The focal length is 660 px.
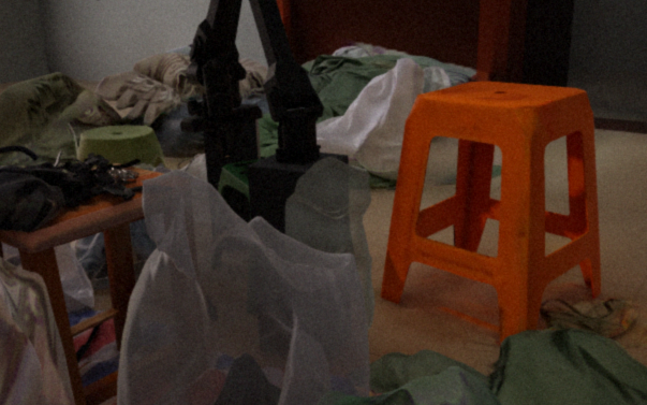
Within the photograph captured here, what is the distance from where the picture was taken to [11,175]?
99.0 cm

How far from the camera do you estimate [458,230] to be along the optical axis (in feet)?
5.77

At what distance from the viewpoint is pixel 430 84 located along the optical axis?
316.3cm

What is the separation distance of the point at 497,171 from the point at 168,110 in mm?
1456

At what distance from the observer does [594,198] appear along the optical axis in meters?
1.47

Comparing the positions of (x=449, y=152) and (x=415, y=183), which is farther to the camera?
(x=449, y=152)

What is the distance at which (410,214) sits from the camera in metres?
1.46

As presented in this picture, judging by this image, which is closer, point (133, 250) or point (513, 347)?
point (513, 347)

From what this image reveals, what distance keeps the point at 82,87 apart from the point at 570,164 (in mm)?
2157

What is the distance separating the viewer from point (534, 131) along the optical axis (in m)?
1.25

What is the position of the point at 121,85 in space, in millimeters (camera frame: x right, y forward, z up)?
(-873, 2877, 506)

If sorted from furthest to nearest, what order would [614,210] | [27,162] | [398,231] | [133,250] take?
[27,162], [614,210], [133,250], [398,231]

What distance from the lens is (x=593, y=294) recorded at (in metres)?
1.52

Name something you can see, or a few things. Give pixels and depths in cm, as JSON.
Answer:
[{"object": "dark pouch", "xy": [9, 192], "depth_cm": 93.1}, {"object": "orange plastic stool", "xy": [528, 271], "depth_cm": 129.3}]

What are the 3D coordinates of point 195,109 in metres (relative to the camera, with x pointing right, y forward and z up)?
(-0.289, 1.503, 0.211)

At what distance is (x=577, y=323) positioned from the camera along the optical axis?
1.39m

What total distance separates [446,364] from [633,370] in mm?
354

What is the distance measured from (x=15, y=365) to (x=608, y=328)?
3.711ft
